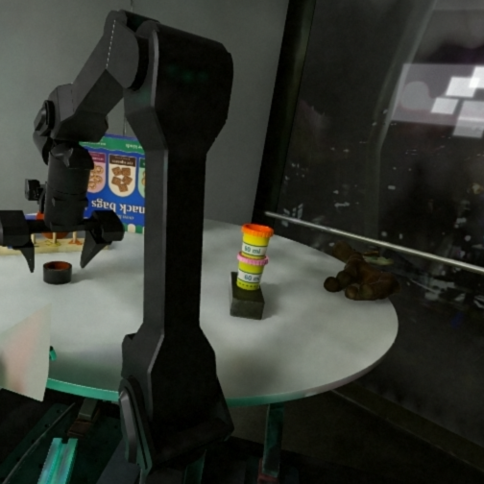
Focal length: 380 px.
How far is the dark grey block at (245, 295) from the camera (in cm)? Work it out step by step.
Physical span ≈ 5.5 cm
Edges: (228, 295), (263, 295)
Apparent span = 263 − 228 = 35 px
Depth = focal length × physical span / apparent span = 380 × 5.5 / 35 = 59.7 cm
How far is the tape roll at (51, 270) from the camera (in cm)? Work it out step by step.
Physical span ≈ 4.4 cm
Edges: (43, 273), (71, 273)
Apparent span = 71 − 43 = 28 px
Depth = focal length × physical span / apparent span = 380 × 4.4 / 28 = 59.7 cm
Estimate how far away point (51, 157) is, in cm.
50.2
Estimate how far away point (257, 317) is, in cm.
58.1
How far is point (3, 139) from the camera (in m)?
1.134
